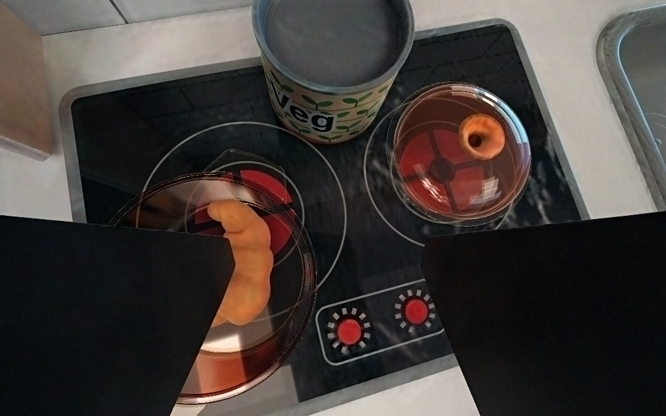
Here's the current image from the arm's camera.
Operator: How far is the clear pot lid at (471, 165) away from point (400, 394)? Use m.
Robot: The direct distance between the clear pot lid at (471, 165) and point (400, 394) works out to 0.126 m.
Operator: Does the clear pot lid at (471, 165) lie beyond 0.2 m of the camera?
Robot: No.
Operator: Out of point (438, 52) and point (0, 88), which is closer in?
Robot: Of the two, point (438, 52) and point (0, 88), the one nearest the camera is point (0, 88).
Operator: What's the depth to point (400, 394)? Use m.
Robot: The depth of point (400, 394) is 0.150 m.
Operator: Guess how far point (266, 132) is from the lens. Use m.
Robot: The camera is separated from point (266, 132) by 0.162 m.
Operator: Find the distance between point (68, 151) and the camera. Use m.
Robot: The z-distance from the camera to point (68, 151) is 0.150 m.
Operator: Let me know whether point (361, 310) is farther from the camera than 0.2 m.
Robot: No.
